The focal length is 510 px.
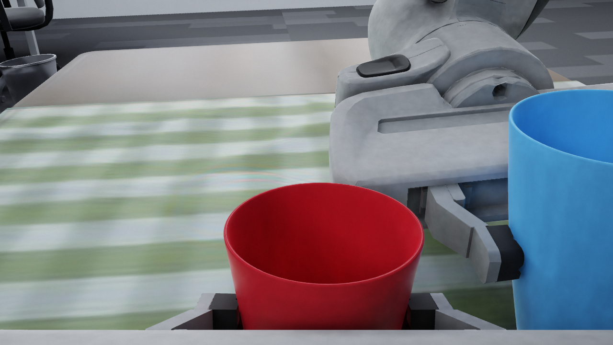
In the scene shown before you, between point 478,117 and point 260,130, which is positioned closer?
point 478,117

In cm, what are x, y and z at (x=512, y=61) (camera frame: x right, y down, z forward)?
(11.6, -6.3, 28.9)

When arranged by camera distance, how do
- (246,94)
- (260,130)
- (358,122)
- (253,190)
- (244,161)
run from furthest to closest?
(246,94), (260,130), (244,161), (253,190), (358,122)

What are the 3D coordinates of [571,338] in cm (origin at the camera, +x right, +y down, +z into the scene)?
(6.9, 4.3, 13.4)

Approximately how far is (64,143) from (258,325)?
0.422 meters

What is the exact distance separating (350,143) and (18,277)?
224mm

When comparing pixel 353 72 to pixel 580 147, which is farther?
pixel 353 72

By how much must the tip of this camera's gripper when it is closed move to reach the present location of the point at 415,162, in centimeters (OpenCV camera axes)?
(4.6, -5.7, 4.8)

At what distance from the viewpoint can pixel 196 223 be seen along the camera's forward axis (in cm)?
36.8

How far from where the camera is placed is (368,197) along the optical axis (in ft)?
0.649

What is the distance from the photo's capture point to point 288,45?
0.888 metres

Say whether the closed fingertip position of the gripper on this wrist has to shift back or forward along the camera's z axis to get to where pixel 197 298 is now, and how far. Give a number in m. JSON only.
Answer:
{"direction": "forward", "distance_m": 0.102}

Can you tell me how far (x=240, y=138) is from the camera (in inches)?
20.04

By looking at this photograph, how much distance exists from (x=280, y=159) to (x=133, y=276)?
0.184 meters

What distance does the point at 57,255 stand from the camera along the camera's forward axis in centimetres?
33.7

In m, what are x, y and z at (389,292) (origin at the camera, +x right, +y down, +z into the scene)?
(0.025, 0.035, 0.152)

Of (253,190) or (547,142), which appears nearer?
(547,142)

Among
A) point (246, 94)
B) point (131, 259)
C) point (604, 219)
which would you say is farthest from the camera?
point (246, 94)

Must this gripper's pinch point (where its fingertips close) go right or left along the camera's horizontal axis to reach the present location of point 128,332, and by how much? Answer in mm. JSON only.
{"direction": "left", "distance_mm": 54}

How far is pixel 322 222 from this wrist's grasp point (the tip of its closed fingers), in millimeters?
35

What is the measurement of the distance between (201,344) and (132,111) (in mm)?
506

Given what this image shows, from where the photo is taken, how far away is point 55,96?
0.660 metres

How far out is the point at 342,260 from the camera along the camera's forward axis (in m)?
0.211

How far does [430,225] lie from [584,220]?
78mm

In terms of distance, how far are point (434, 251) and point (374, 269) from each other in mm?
140

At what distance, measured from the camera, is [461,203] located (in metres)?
0.231

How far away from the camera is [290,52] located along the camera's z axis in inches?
32.96
